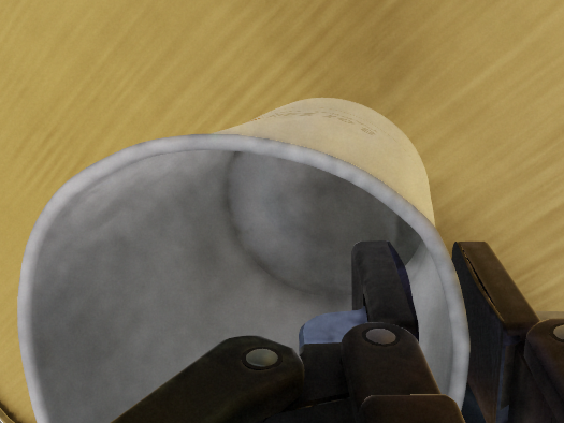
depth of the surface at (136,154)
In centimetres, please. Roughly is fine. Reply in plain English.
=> The camera is separated from the surface at (136,154) by 14 centimetres.
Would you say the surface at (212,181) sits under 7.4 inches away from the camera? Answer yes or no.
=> No.
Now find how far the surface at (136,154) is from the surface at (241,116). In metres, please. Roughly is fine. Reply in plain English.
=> Taking depth into account, the surface at (241,116) and the surface at (136,154) are 0.18 metres apart.
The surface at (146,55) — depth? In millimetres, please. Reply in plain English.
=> Relative to the camera, the surface at (146,55) sits at a depth of 329 millimetres.
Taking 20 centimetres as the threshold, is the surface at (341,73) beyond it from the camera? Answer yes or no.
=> Yes.
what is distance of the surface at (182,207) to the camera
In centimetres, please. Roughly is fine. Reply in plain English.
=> Seen from the camera, the surface at (182,207) lies at a depth of 22 centimetres.
